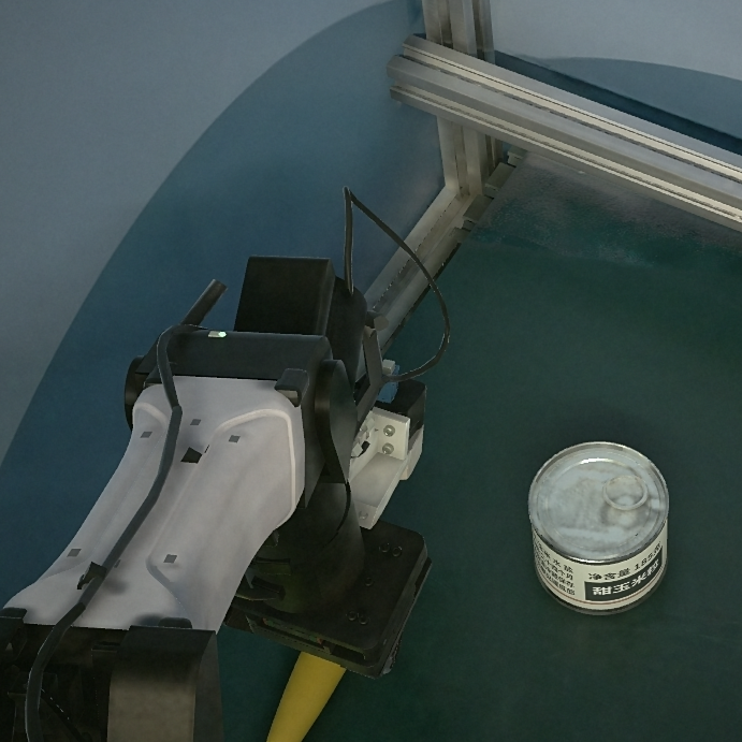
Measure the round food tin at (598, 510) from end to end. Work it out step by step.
True size ≈ 9.3 cm
Endpoints: (598, 441), (598, 615)
Size in the image = 615 - 441 = 174 px
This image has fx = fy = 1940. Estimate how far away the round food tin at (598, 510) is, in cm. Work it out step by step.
Depth = focal length × true size / size in the image = 1940 × 9.3 / 174 = 103.7 cm
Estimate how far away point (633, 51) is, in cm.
113.7
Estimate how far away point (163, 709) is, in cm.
58.1
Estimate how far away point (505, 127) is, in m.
1.154
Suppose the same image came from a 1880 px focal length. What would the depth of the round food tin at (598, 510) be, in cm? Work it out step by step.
Depth = focal length × true size / size in the image = 1880 × 9.3 / 174 = 100.5 cm
